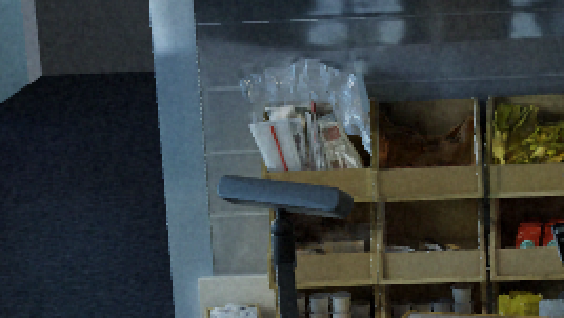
> Compute the norm of the vector from the wrapped cutlery packs at (299, 144) to point (501, 222). Use m.
0.37 m.
> Estimate how far from the lens the wrapped cutlery packs at (299, 144) is. Use m.
2.65 m.
> What distance is point (501, 222) from the camera at in m?
2.79 m.
> What's the distance from my viewpoint to point (276, 154) in m?
2.65 m.
> Say how far point (451, 95) is from point (276, 154). Use m.
0.32 m.
> I want to know how far point (411, 38) is from the camera. Use m.
2.76 m.
